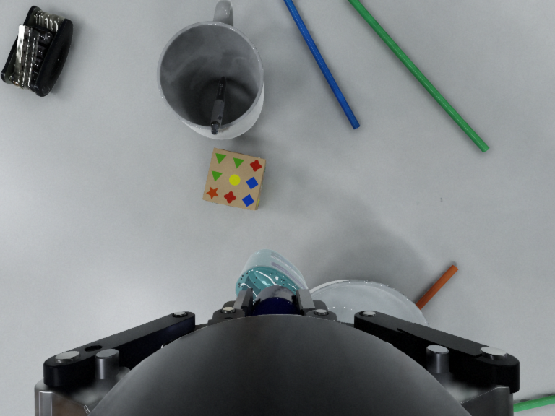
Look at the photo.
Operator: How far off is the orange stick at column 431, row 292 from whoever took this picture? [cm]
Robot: Depth: 41.5cm.
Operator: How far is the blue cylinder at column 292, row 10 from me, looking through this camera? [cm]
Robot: It's roughly 40.6cm from the lens.
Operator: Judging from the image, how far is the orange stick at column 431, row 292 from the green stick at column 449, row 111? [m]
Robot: That's roughly 0.205m.
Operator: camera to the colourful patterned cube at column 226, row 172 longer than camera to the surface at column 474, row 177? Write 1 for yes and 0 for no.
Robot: 0
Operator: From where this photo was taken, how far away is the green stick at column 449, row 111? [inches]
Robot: Its depth is about 16.2in.
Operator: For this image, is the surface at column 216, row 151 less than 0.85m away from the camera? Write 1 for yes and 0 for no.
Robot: 1
